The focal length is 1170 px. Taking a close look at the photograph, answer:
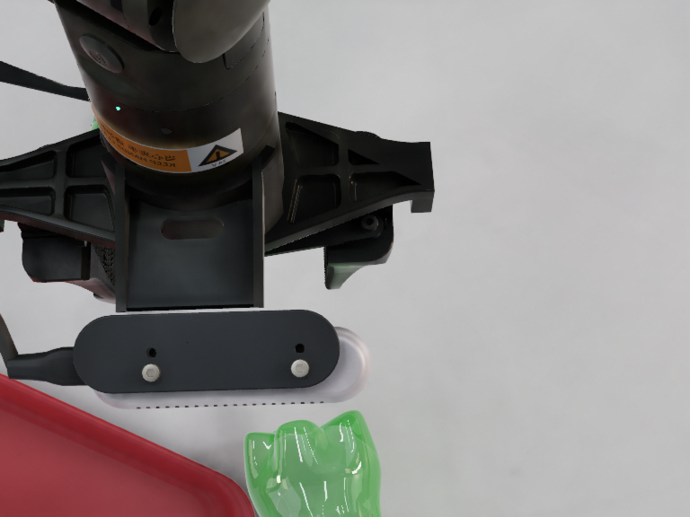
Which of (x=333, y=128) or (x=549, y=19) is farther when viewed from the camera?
(x=549, y=19)

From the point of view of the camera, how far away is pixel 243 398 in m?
0.361

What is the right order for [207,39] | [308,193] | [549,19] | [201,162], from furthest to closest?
[549,19] → [308,193] → [201,162] → [207,39]

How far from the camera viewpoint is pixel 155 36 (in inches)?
10.96

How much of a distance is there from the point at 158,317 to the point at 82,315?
0.266 m

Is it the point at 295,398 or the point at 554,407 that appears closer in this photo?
the point at 295,398

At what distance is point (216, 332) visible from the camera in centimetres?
35.6

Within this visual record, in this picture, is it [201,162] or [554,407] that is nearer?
[201,162]

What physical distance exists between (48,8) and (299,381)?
36.6 centimetres

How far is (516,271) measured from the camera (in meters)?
0.603

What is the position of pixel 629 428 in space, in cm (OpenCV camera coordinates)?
(14.2, 8.5, 58.6)

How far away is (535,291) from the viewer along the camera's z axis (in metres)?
0.600

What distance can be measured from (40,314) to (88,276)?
192 millimetres

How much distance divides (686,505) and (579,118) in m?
0.204

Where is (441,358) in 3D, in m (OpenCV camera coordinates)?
(0.049, 0.051, 0.597)

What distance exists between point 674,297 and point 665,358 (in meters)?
0.032

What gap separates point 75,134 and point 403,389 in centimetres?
22.2

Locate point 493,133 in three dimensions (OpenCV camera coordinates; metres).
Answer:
(0.078, -0.066, 0.616)

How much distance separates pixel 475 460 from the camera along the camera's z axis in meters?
0.587

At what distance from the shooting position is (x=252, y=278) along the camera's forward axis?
0.362m

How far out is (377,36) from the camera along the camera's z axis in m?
0.629

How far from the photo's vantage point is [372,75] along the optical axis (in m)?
0.625

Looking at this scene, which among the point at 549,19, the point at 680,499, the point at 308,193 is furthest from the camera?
the point at 549,19
